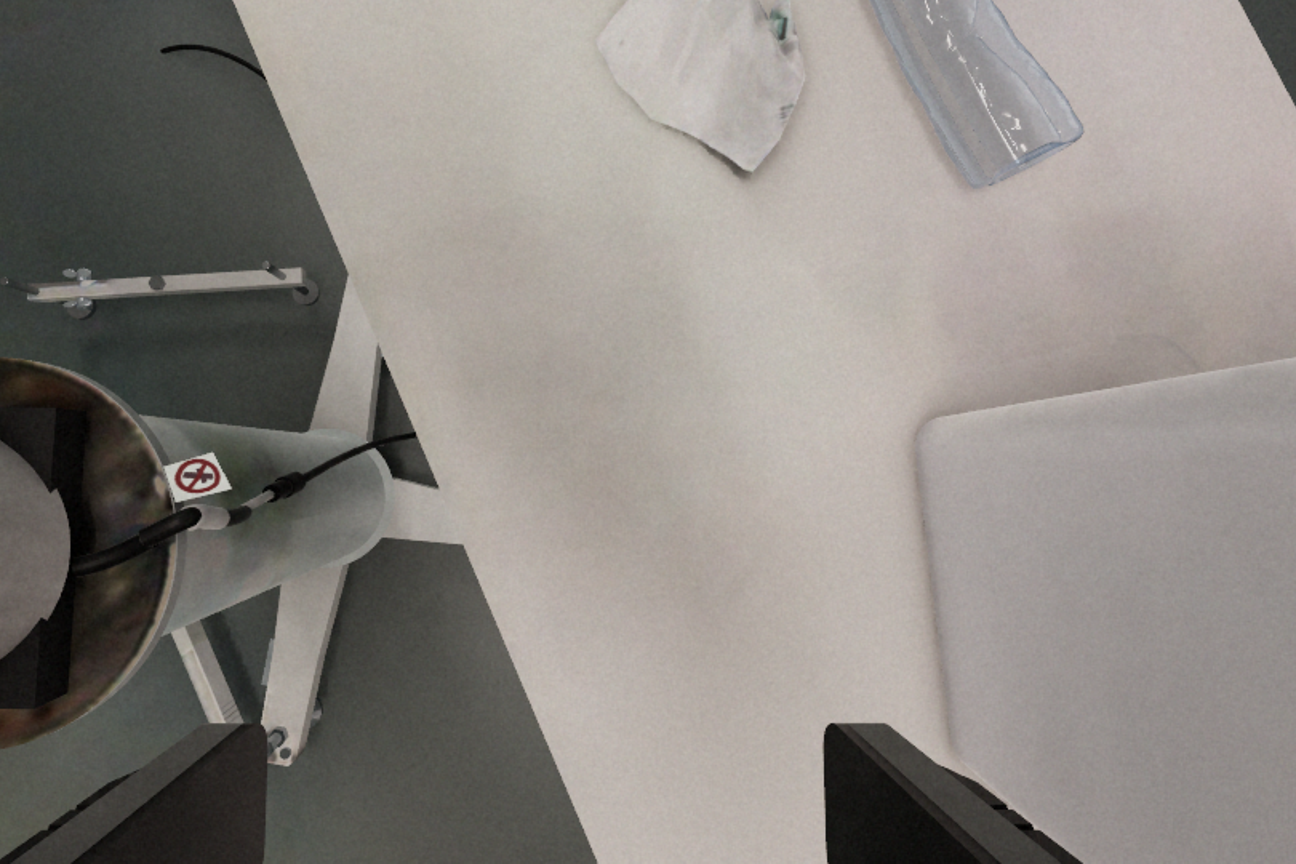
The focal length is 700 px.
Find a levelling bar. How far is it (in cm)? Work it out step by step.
Pixel: (79, 295)
Edges: (27, 297), (308, 279)
Size in pixels = √((308 - 27)² + (297 - 279)²) = 282 px
Real size ≈ 43.3 cm
Depth = focal length · real size / size in pixels = 700 · 43.3 / 282 = 107.5 cm
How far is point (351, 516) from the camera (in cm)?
88.1
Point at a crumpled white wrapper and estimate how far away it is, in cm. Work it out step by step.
Pixel: (714, 31)
Edges: (625, 3), (798, 97)
Size in pixels = √((798 - 625)² + (97 - 3)²) = 197 px
Real size ≈ 12.2 cm
Depth = focal length · real size / size in pixels = 700 · 12.2 / 197 = 43.4 cm
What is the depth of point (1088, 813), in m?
0.29
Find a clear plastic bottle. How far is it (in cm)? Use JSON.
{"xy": [972, 88], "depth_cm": 39.5}
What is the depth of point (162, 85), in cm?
121.5
